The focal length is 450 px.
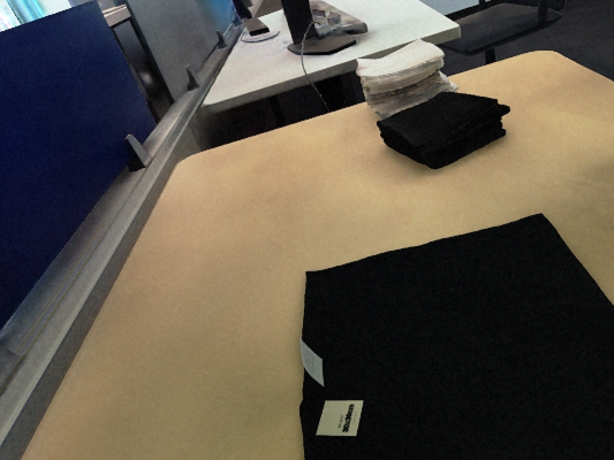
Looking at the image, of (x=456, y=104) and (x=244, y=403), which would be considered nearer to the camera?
(x=244, y=403)

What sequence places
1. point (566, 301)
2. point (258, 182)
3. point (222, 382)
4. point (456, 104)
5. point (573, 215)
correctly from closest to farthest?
point (566, 301), point (222, 382), point (573, 215), point (456, 104), point (258, 182)

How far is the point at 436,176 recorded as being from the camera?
28.74 inches

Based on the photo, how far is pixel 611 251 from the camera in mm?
495

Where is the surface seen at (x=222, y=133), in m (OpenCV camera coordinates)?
(-0.296, -0.339, 1.606)

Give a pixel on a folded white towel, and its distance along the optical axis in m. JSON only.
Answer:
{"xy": [419, 53], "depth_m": 0.944}

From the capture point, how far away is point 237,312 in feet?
2.00

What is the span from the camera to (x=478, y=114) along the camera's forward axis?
2.444 feet

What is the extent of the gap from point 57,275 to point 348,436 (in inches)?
21.18

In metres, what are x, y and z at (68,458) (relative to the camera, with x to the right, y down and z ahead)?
(-0.259, 0.248, 0.496)

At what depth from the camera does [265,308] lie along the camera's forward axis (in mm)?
596

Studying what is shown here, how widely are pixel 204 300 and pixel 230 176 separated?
401mm

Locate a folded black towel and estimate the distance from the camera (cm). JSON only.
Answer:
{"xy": [427, 155], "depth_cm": 74.7}

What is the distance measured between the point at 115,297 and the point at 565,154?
0.72 metres

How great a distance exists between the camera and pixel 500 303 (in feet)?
1.58

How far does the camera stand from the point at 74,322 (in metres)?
0.66

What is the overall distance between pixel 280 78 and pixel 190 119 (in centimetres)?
28.9

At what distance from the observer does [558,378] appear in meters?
0.40

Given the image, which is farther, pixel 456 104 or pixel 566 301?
pixel 456 104
